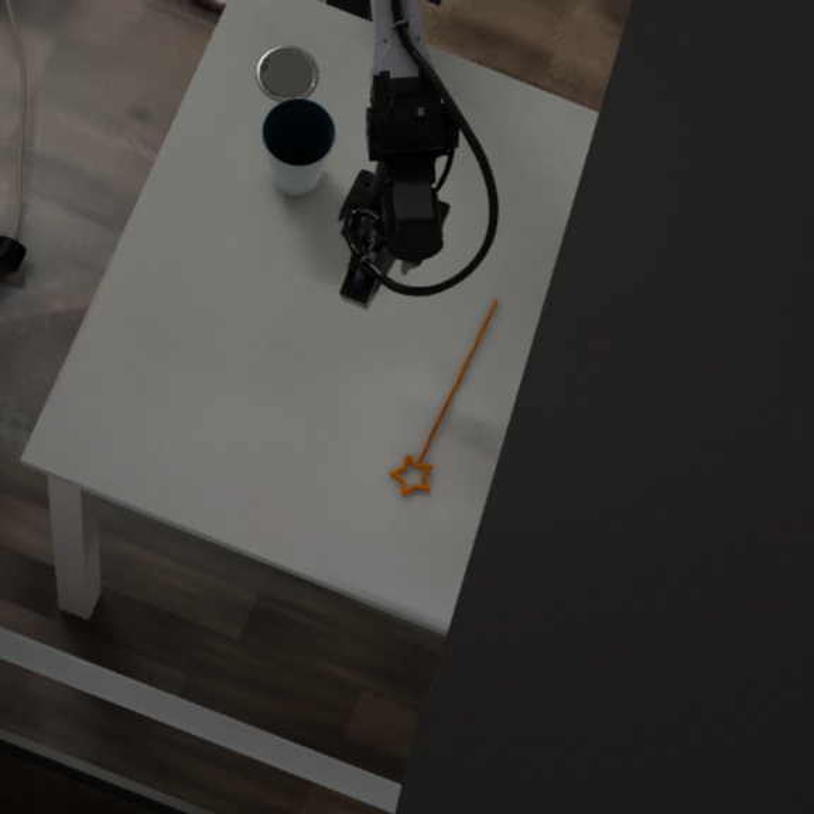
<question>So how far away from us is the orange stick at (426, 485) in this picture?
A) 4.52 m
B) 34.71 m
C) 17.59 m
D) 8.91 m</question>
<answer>A)</answer>
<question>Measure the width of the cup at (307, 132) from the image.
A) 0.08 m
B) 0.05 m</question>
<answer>A)</answer>
